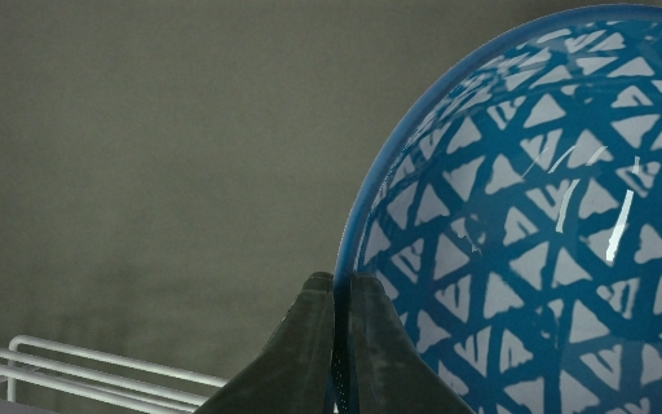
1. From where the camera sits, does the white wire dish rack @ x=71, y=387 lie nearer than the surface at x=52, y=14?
yes
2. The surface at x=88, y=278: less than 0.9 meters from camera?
yes
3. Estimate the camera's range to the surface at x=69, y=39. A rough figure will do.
around 0.35 meters
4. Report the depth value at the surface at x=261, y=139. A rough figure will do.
around 0.34 meters
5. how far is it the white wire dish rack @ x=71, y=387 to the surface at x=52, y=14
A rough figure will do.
around 0.17 meters
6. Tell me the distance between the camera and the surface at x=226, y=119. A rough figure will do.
around 0.34 meters
